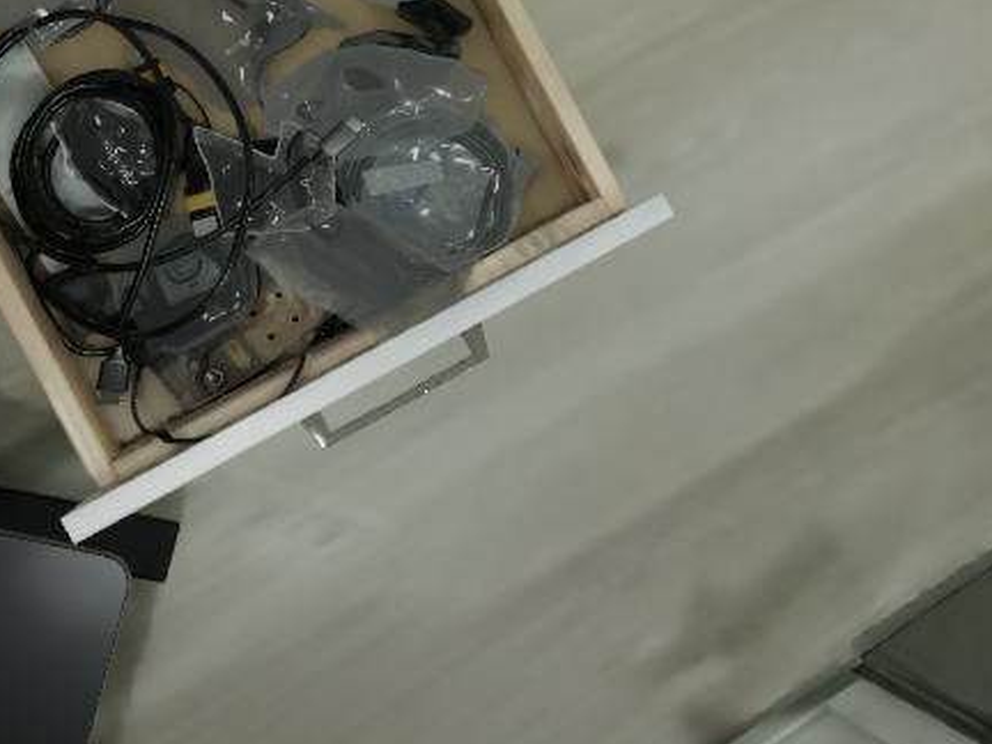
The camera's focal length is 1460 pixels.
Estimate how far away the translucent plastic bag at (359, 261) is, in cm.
100.5
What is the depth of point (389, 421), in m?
1.846
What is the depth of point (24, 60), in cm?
105.6
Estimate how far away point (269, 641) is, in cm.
179.1
